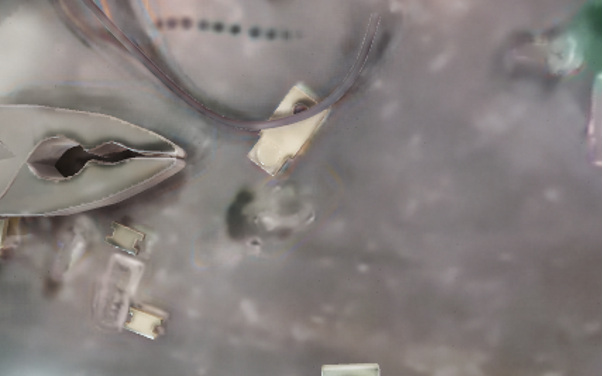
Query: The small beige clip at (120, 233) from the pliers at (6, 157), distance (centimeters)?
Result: 3.4 centimeters
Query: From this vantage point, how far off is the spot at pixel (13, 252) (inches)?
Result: 5.2 inches
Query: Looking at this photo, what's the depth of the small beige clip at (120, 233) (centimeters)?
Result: 12.4 centimeters
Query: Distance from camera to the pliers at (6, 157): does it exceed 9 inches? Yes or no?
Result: no
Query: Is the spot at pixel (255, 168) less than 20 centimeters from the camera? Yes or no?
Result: yes
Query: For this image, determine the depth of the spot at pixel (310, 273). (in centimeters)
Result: 11.8 centimeters
